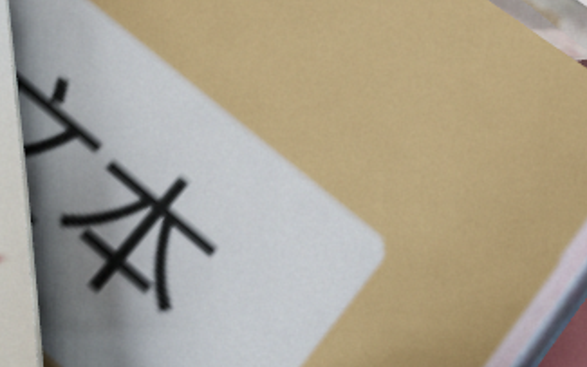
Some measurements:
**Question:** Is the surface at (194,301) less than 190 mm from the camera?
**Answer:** Yes.

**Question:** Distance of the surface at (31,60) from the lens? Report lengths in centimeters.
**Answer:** 8.3

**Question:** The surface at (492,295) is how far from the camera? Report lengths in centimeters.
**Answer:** 10.2

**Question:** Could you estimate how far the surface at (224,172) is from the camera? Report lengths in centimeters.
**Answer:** 9.2

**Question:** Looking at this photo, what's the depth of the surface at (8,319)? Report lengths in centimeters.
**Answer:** 6.9

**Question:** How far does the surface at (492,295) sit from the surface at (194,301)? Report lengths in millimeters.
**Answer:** 51

